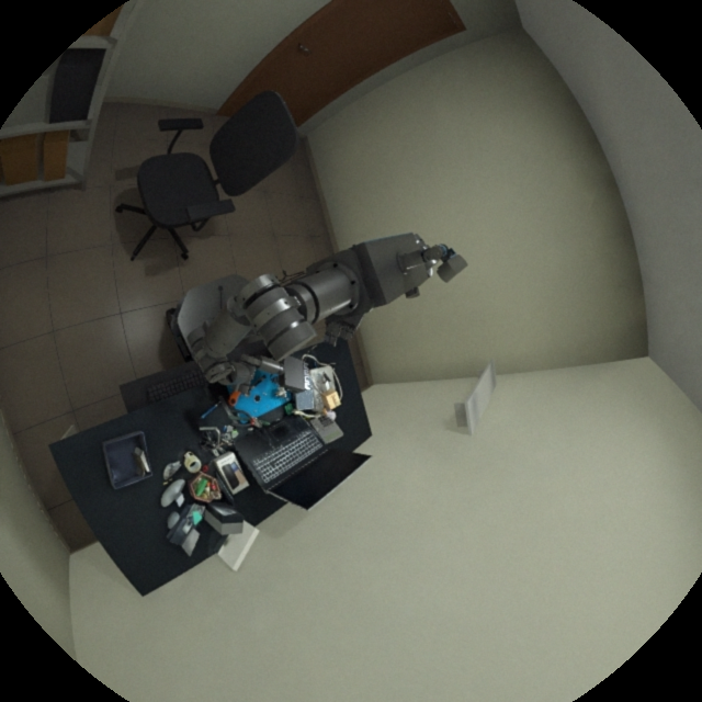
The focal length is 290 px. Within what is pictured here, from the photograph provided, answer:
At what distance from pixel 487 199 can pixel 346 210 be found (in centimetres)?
138.6

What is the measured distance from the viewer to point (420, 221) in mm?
2224

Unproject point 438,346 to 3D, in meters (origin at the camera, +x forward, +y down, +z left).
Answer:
(2.446, -0.044, -0.769)

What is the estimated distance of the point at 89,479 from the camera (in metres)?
0.594

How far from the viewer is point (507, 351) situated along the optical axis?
81.70 inches

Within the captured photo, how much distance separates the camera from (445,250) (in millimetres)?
710

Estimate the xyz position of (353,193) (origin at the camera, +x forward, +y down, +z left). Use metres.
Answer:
(2.523, -1.547, -0.027)

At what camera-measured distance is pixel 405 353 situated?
2.671 m

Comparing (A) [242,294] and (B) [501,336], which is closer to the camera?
(A) [242,294]

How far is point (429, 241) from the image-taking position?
2235 millimetres

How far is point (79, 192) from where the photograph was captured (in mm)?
1011

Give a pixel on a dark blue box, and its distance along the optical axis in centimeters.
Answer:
(119,475), 68.1 centimeters

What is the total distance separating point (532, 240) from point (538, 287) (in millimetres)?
359

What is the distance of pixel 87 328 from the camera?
112.0 cm

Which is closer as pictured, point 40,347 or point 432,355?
point 40,347

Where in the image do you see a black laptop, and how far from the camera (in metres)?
(283, 465), 1.084 metres

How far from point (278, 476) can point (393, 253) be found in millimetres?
913

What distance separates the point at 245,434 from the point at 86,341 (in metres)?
1.110

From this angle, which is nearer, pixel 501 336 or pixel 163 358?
pixel 163 358
